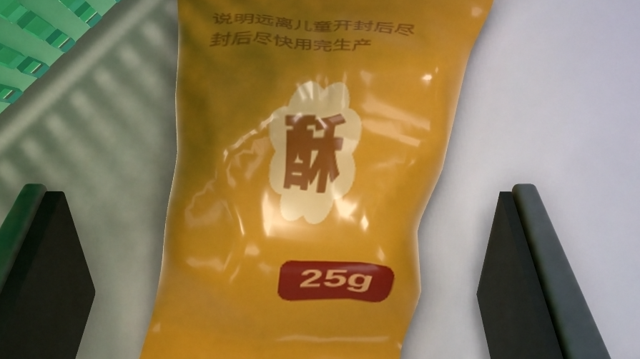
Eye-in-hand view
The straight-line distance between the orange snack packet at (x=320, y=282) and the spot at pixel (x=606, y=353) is 5.5 cm.
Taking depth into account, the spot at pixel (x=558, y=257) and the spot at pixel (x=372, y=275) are 3.6 cm apart.
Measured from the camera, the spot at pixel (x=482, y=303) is 13.8 cm away.
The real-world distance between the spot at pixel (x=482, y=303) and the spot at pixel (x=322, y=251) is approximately 3.3 cm.
